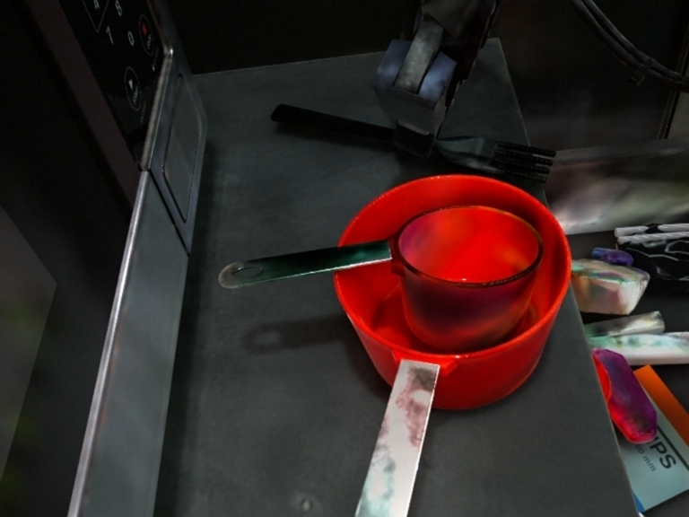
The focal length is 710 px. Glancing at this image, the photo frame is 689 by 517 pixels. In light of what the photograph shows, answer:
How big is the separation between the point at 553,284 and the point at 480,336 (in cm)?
3.9

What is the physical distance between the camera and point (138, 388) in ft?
0.831

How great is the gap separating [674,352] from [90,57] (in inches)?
14.15

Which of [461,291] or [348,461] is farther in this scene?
[348,461]

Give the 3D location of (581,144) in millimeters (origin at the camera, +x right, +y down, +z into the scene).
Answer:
(174, -84, 524)

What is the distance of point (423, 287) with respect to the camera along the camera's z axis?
26.6cm

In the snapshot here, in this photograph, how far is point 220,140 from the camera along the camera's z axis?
0.421 metres

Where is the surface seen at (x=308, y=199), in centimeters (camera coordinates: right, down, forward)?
(-1.9, -3.1, 38.0)

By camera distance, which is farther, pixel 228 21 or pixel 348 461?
pixel 228 21

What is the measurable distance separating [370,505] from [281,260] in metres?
0.103

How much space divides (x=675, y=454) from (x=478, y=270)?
179 millimetres

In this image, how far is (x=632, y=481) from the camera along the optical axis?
0.385m

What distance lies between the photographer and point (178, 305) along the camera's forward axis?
30.8 cm

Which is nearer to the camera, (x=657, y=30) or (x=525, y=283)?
(x=525, y=283)

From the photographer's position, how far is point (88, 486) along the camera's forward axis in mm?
207

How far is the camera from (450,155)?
0.373 m

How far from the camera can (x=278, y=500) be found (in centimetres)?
27.7
